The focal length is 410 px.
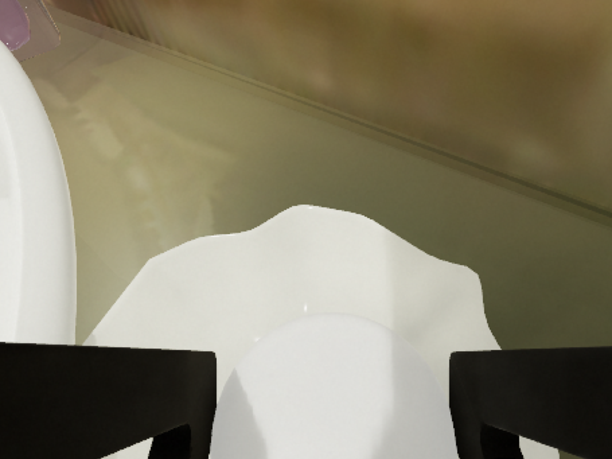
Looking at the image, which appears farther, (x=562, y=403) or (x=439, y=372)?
(x=439, y=372)

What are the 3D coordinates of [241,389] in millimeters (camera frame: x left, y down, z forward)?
(12, 29, 78)

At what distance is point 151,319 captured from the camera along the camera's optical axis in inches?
4.02

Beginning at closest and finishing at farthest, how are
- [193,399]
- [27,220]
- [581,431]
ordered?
[581,431] → [193,399] → [27,220]

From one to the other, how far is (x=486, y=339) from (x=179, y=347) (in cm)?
7.4

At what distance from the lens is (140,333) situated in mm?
100

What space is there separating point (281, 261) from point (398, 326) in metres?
0.036

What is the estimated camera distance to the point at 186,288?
10.8 cm

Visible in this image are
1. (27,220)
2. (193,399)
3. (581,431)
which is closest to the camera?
(581,431)

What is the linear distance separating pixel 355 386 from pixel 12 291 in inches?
4.53

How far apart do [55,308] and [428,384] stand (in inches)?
2.91

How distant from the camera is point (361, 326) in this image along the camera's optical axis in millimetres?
84

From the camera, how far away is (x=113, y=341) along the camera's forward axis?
9.6 cm

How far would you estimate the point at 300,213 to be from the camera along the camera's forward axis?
0.108 metres

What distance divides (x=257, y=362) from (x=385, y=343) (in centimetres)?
2.5

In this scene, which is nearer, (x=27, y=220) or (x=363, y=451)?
(x=363, y=451)

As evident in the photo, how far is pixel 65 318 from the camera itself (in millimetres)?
85

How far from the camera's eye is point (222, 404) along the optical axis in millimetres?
77

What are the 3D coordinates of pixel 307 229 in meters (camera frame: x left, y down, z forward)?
(-0.001, 0.000, 0.111)

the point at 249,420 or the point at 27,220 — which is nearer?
the point at 249,420

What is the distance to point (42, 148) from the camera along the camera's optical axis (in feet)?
0.349

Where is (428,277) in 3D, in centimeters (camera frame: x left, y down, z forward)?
(-3.1, 1.2, 10.2)

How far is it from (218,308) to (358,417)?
0.052m
